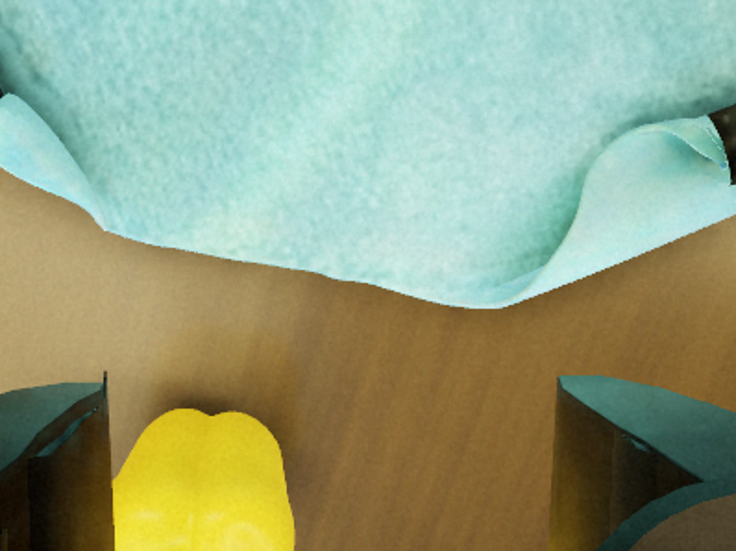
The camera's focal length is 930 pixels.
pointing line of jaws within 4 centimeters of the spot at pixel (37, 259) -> No
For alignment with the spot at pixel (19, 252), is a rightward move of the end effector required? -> No
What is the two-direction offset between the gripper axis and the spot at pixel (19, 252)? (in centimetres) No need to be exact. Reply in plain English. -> To center the spot at pixel (19, 252) on the tool axis, the gripper moves 7 centimeters to the left and 2 centimeters up.
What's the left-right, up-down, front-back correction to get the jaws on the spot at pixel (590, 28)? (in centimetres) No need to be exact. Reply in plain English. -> The arm brings its fingertips to the spot at pixel (590, 28) by translating the gripper 6 centimeters to the right, 7 centimeters up and 10 centimeters forward.
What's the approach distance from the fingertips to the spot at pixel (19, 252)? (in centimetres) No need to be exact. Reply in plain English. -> Along the gripper's pointing direction, the spot at pixel (19, 252) lies ahead of the fingertips by 11 centimeters.
